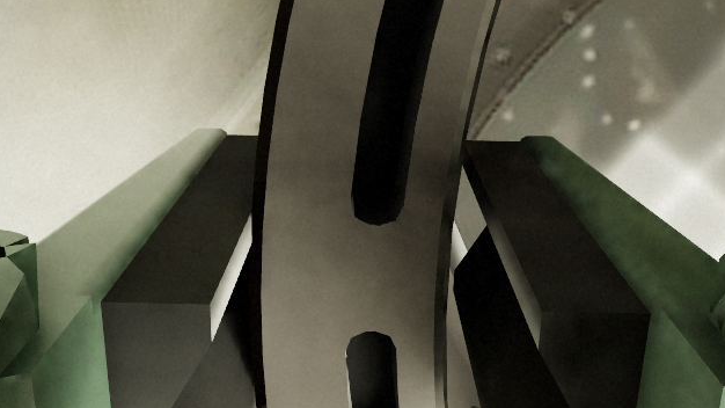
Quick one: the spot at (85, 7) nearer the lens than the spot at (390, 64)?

no

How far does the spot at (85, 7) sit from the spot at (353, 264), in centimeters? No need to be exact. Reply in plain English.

Straight-line distance, the spot at (353, 264) to the spot at (85, 7): 13 cm.

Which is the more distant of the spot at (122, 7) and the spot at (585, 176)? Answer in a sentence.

Of the two, the spot at (122, 7) and the spot at (585, 176), the farther is the spot at (122, 7).

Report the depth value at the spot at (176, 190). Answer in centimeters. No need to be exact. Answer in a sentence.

In this image, the depth of the spot at (176, 190) is roughly 8 cm.

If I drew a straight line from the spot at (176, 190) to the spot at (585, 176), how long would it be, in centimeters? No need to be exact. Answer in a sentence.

From the spot at (176, 190) to the spot at (585, 176) it is 4 cm.

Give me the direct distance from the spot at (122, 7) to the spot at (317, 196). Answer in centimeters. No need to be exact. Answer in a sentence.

The spot at (317, 196) lies at a distance from the spot at (122, 7) of about 13 cm.

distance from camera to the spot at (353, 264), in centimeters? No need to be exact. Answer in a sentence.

Looking through the camera, the spot at (353, 264) is about 7 cm away.

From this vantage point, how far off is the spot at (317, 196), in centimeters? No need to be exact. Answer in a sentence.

As far as I can tell, the spot at (317, 196) is 7 cm from the camera.

